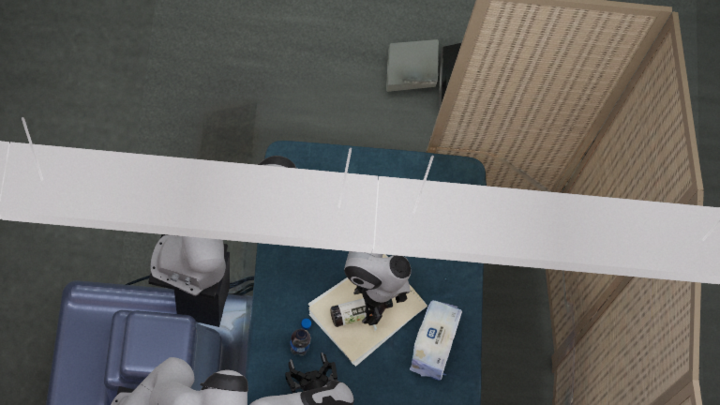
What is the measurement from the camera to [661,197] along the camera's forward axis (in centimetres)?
396.5

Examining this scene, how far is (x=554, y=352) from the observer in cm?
522.5

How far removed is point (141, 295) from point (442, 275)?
0.995 meters

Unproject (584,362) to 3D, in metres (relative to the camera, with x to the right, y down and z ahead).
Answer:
(0.717, 0.510, 4.734)

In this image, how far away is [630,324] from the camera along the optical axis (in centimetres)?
418.3

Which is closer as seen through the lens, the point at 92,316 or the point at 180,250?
the point at 180,250

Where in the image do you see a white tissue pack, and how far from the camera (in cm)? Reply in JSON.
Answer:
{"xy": [428, 361], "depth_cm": 434.7}

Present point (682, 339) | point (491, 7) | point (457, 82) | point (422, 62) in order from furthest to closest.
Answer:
1. point (422, 62)
2. point (457, 82)
3. point (491, 7)
4. point (682, 339)

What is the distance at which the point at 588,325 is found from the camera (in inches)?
186.58

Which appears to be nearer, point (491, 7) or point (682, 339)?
point (682, 339)

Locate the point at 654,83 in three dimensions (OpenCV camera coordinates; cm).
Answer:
(79.6, -32.0, 400.5)

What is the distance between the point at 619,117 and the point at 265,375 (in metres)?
1.291

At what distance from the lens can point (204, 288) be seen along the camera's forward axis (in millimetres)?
4455

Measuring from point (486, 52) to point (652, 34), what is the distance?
463mm

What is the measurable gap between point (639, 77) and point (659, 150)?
0.267 metres

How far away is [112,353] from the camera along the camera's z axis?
4.435 meters

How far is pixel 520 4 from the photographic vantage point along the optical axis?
3858mm

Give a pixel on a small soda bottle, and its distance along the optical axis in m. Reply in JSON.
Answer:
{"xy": [297, 342], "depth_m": 4.321}

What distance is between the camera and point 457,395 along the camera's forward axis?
442.8 centimetres

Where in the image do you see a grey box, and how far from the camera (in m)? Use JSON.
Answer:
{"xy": [419, 61], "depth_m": 5.582}
